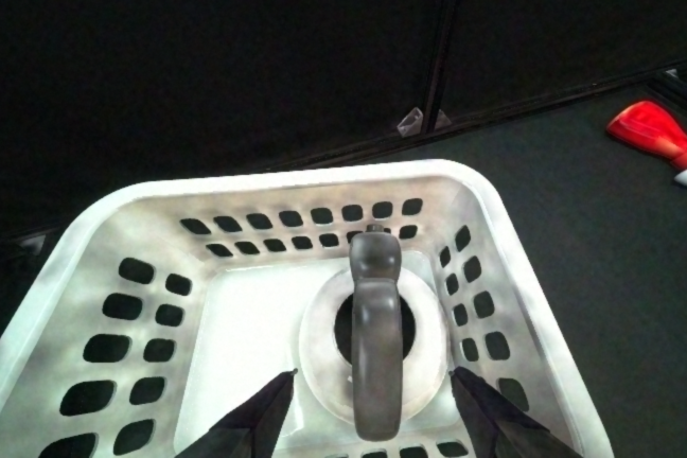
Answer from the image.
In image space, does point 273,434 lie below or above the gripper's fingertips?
below

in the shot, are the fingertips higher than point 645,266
no

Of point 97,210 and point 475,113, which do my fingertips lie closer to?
point 97,210

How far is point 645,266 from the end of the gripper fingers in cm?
roughly 32.7 centimeters

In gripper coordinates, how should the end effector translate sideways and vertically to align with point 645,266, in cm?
28.5 centimeters right, 3.4 centimeters down

